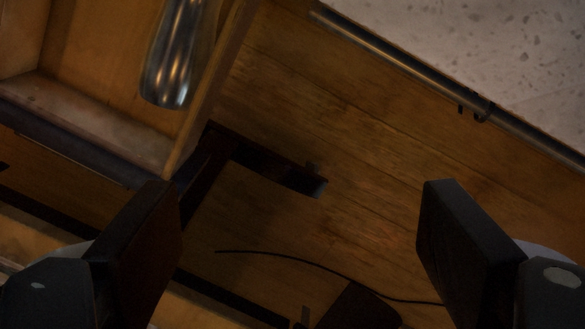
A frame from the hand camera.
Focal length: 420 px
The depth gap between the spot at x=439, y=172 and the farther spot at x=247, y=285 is 0.9 feet.
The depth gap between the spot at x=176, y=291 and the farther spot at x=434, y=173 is 2.2 feet.
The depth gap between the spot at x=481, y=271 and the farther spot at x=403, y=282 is 4.5 feet.
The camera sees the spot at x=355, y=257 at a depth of 4.6 feet.
